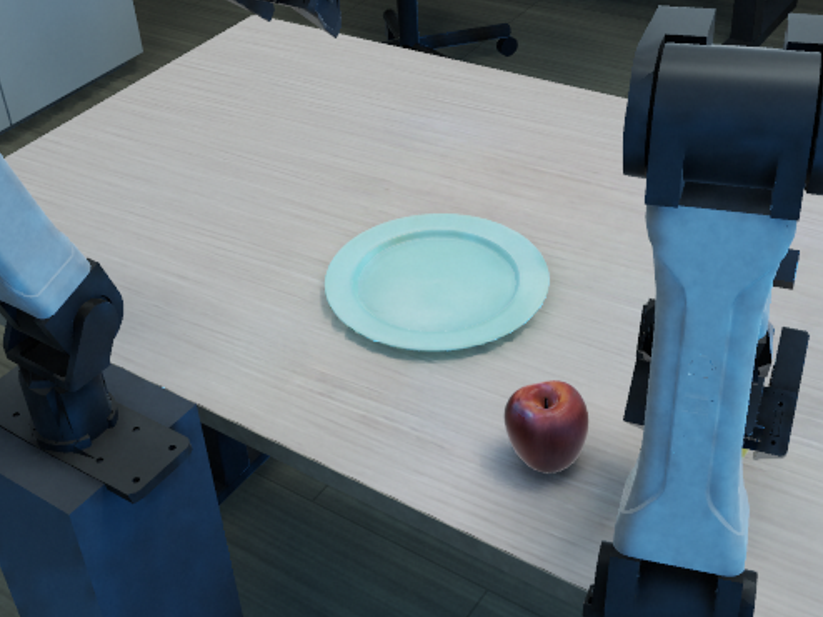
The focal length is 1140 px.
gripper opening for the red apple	3 inches
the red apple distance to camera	37 inches
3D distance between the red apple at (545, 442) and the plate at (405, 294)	12 inches
